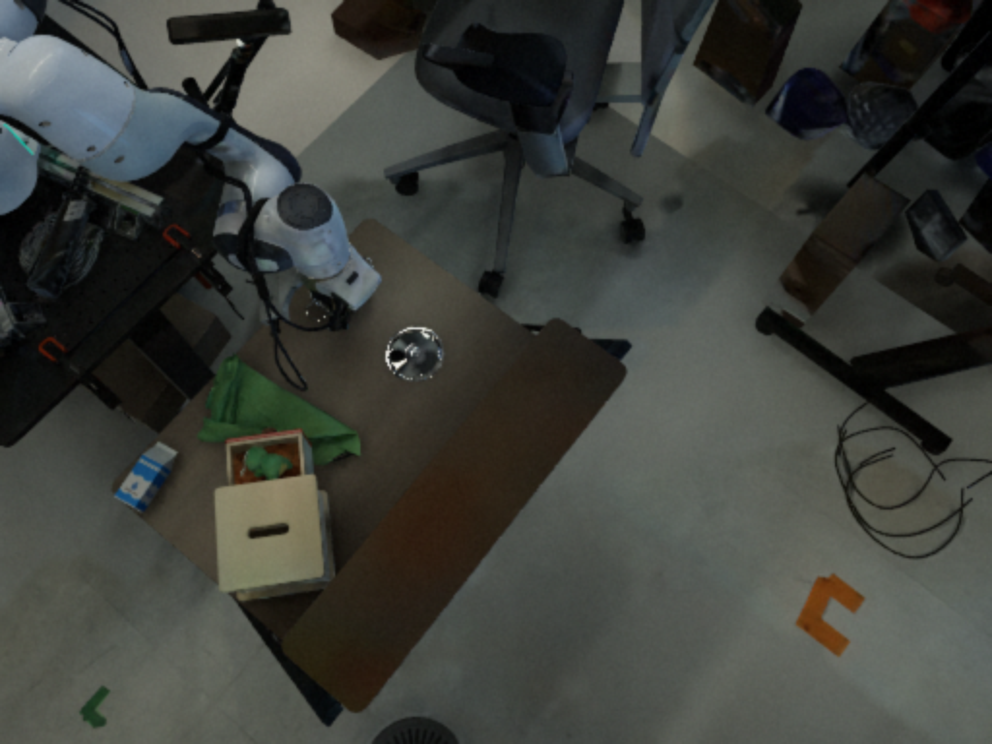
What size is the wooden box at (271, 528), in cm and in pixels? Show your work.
Actual span ≈ 25.3 cm
Opposite edges: (263, 430), (278, 596)
Span in the image = sqrt((278 - 263)^2 + (596 - 430)^2) = 167 px
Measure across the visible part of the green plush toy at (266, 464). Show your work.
Actual span ≈ 6.6 cm
Opposite edges: (244, 456), (284, 472)
Span in the image = sqrt((284 - 244)^2 + (472 - 456)^2) = 43 px
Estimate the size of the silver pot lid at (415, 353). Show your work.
Actual span ≈ 9.6 cm
Opposite edges: (386, 353), (443, 353)
Span in the image = 443 - 386 = 57 px
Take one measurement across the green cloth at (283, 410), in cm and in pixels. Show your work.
Actual span ≈ 22.2 cm
Opposite edges: (208, 395), (342, 422)
Span in the image = sqrt((342 - 208)^2 + (422 - 395)^2) = 137 px
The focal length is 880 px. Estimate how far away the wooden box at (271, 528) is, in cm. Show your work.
Depth = focal length * actual span / span in the image = 880 * 25.3 / 167 = 133.3 cm
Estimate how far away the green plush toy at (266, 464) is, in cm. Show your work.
Depth = focal length * actual span / span in the image = 880 * 6.6 / 43 = 135.1 cm
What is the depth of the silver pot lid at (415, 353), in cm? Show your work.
Depth = focal length * actual span / span in the image = 880 * 9.6 / 57 = 148.2 cm
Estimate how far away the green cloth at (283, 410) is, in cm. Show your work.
Depth = focal length * actual span / span in the image = 880 * 22.2 / 137 = 142.6 cm
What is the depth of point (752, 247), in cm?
236.0
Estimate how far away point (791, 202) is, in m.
2.41
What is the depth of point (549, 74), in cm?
155.3
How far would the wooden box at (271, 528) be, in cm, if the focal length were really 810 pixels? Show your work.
Depth = focal length * actual span / span in the image = 810 * 25.3 / 167 = 122.7 cm
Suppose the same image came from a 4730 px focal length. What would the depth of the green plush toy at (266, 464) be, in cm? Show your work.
Depth = focal length * actual span / span in the image = 4730 * 6.6 / 43 = 726.0 cm
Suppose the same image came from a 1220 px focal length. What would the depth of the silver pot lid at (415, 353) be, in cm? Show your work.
Depth = focal length * actual span / span in the image = 1220 * 9.6 / 57 = 205.5 cm
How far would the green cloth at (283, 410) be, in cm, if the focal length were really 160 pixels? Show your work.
Depth = focal length * actual span / span in the image = 160 * 22.2 / 137 = 25.9 cm
